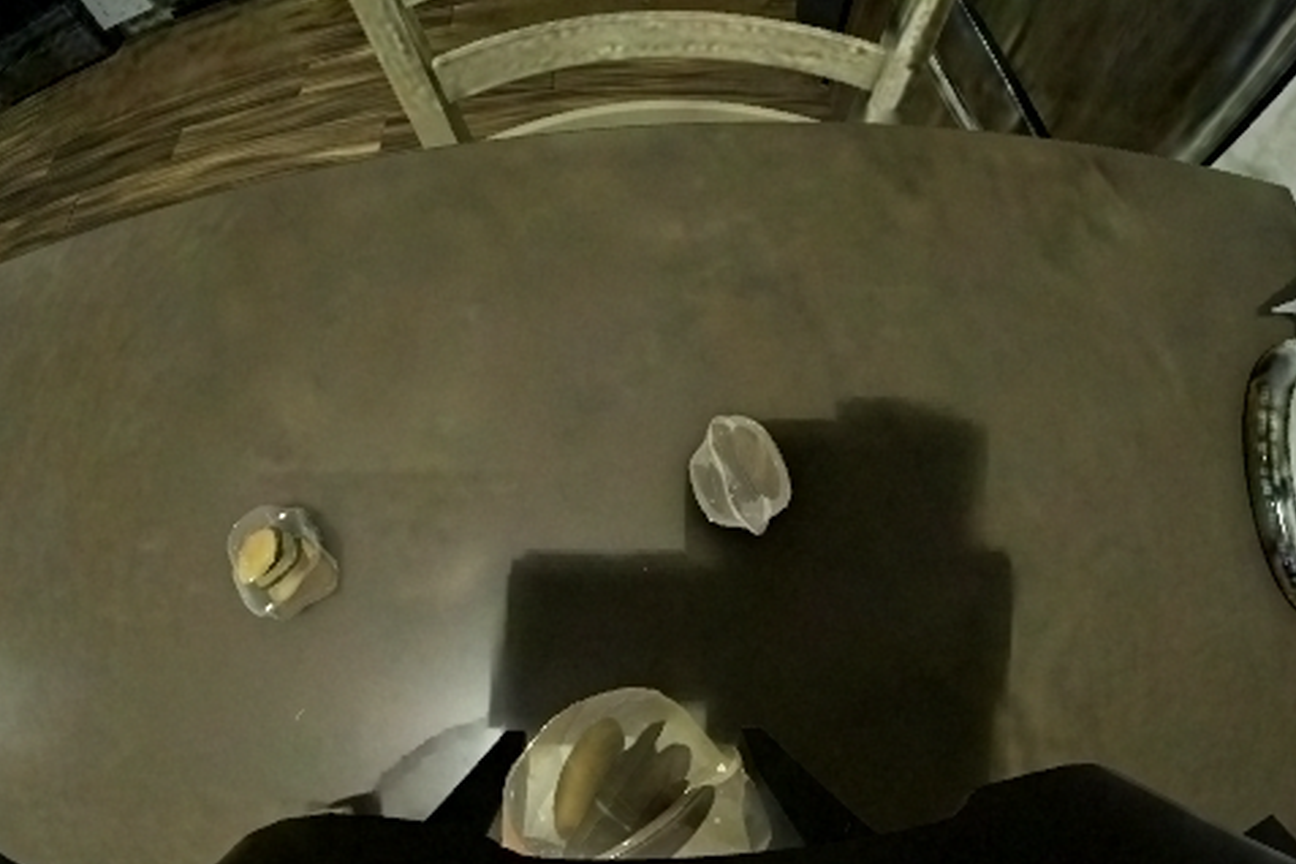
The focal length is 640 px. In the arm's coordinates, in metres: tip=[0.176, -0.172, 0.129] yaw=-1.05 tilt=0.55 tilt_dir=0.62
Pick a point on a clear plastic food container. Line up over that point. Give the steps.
Clear plastic food container: at (278, 577)
Going straight down, the gripper lands at: (637, 686)
Gap right in the image: about -0.139 m
Gap up in the image: about 0.036 m
Image right, in the arm's axes = (cos(yaw), sin(yaw)) = (cos(-1.05), sin(-1.05)) = (0.498, -0.867)
Image up, in the arm's axes = (-sin(yaw), cos(yaw)) = (0.867, 0.498)
Move = gap right * image right + gap up * image up = -0.139 * (0.498, -0.867) + 0.036 * (0.867, 0.498) = (-0.038, 0.138) m
New position = tip + move = (0.176, -0.172) + (-0.038, 0.138) = (0.138, -0.034) m
Length of the move = sqrt((-0.038)^2 + 0.138^2) = 0.143 m
Already lined up (within 0.02 m)? 0.143 >= 0.02, so no
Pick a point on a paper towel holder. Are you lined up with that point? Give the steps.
Paper towel holder: at (1286, 539)
Going straight down, the gripper lands at: (637, 686)
Gap right in the image: about 0.359 m
Gap up in the image: about 0.026 m
Image right, in the arm's axes = (cos(yaw), sin(yaw)) = (cos(-1.05), sin(-1.05)) = (0.498, -0.867)
Image up, in the arm's axes = (-sin(yaw), cos(yaw)) = (0.867, 0.498)
Move = gap right * image right + gap up * image up = 0.359 * (0.498, -0.867) + 0.026 * (0.867, 0.498) = (0.201, -0.298) m
New position = tip + move = (0.176, -0.172) + (0.201, -0.298) = (0.377, -0.470) m
Length of the move = sqrt(0.201^2 + (-0.298)^2) = 0.359 m
Lined up (within 0.02 m)? 0.359 >= 0.02, so no
